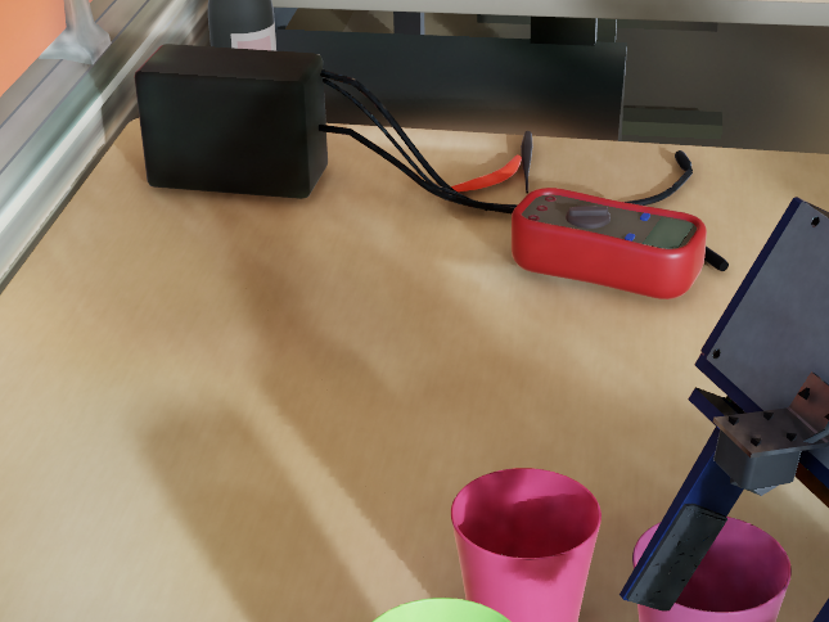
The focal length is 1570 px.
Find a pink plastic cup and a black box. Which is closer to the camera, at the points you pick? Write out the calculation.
Pink plastic cup: at (549, 513), depth ≈ 84.1 cm
Black box: at (187, 103), depth ≈ 127.1 cm
Depths: 84.1 < 127.1
Answer: pink plastic cup
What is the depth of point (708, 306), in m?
1.148
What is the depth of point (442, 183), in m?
1.293
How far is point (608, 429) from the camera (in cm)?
101.6
